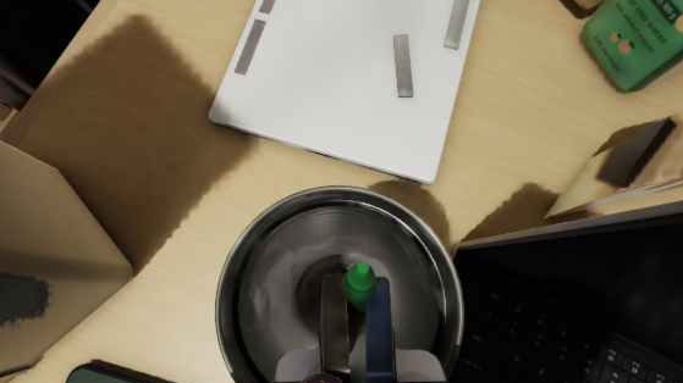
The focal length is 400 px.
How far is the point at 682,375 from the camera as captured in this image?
0.288 meters

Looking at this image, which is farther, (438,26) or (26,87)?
(26,87)

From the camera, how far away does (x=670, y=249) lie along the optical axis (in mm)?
122

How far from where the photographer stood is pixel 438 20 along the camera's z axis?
1.187 feet

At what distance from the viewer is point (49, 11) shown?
20.64 inches

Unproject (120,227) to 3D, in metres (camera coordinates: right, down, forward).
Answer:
(-0.183, 0.030, 0.323)

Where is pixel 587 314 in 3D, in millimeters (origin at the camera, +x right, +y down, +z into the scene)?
(180, 90, 296)

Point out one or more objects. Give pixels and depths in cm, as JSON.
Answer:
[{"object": "small carton", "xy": [681, 140], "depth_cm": 25.1}]

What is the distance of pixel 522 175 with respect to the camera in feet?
1.111

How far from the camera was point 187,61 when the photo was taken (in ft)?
1.191

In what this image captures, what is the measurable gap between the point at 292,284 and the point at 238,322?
0.125 metres

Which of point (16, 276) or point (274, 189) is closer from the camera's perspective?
point (16, 276)

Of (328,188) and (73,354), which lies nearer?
(328,188)

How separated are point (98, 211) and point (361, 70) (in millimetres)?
253

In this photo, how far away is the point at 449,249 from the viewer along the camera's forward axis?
322 mm

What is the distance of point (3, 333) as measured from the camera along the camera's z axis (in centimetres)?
22.4

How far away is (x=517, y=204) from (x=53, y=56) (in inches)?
25.07

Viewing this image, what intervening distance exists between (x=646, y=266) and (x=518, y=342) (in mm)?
169
